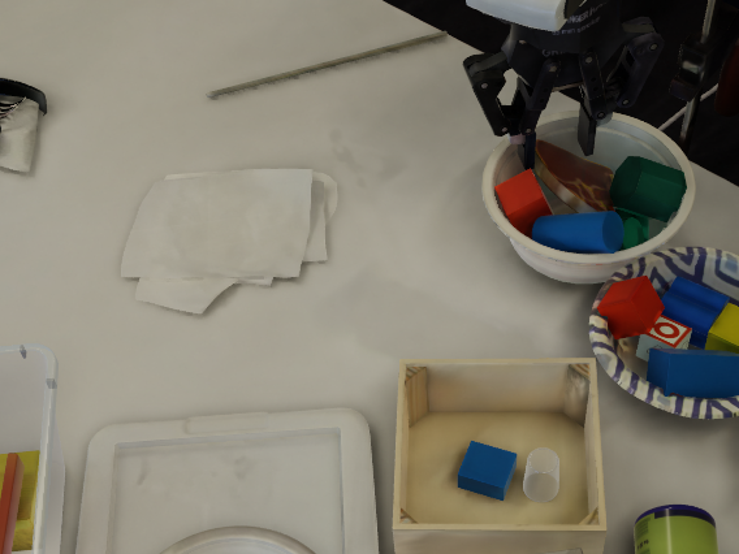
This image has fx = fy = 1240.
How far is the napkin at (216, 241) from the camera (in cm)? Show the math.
Real size ≈ 16.1 cm
Edges: (127, 241), (324, 241)
Size in the image = 324 − 127 = 197 px
Distance from the camera = focal length × real size ÷ size in the image = 1240 × 16.1 ÷ 197 = 101.3 cm
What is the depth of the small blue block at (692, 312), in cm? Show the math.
Real size ≈ 4.0 cm
Edges: (662, 297), (714, 323)
Size in the image = √((714 − 662)² + (323 − 297)²) = 58 px
Distance from the camera = focal length × real size ÷ size in the image = 1240 × 4.0 ÷ 58 = 85.5 cm
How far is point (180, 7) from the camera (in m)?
1.174
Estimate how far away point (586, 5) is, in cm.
79.1
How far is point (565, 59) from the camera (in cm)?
85.4
